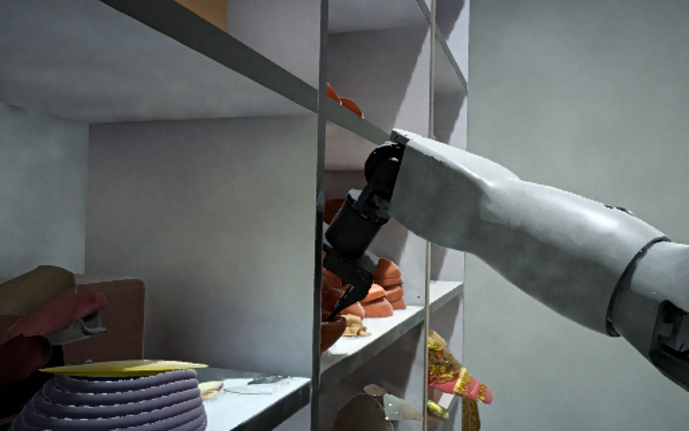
In this photo, of the grey-brown oval disc at <376, 418> and the thin yellow disc at <121, 368>, the more distant one is the grey-brown oval disc.
In this image, the depth of the flat pale sheet at <263, 384> is roughly 61.1cm.
The estimated distance from the grey-brown oval disc at <376, 418> to the thin yellow disc at <121, 368> is 81.1cm.
From the lens, the spot at pixel <22, 357> is about 46.3cm away.
